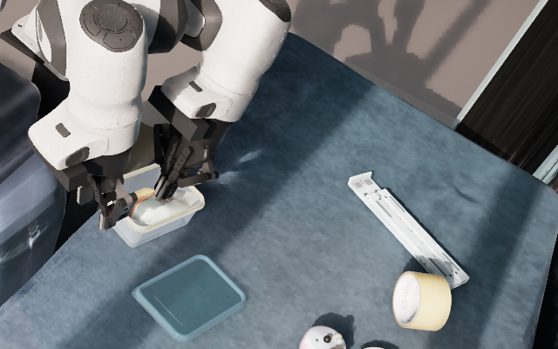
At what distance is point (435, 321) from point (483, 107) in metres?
1.12

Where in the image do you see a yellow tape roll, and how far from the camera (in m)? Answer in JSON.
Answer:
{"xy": [422, 296], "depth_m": 1.304}

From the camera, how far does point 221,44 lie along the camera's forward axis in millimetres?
1117

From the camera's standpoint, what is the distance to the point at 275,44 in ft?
3.66

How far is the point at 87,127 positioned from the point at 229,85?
0.22 metres

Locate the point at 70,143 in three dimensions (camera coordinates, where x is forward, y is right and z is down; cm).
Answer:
(98.7, -24.3, -3.6)

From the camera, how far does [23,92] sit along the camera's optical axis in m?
1.39

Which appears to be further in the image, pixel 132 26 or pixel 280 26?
pixel 280 26

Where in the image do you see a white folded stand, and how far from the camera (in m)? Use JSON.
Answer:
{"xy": [417, 237], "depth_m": 1.511}

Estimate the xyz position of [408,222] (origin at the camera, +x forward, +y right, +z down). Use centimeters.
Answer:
(153.4, 23.4, 8.6)

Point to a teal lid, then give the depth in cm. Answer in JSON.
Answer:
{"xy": [205, 298], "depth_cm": 124.3}

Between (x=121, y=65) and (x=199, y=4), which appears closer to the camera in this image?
(x=121, y=65)

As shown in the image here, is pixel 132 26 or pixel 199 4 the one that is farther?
pixel 199 4

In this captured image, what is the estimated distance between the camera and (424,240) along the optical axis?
1.51 m

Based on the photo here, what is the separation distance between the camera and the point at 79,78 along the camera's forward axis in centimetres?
94.0

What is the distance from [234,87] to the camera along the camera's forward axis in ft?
3.72

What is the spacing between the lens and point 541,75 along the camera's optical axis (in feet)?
6.79

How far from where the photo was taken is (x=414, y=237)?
1508 millimetres

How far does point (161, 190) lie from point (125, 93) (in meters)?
0.32

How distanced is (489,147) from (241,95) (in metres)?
1.22
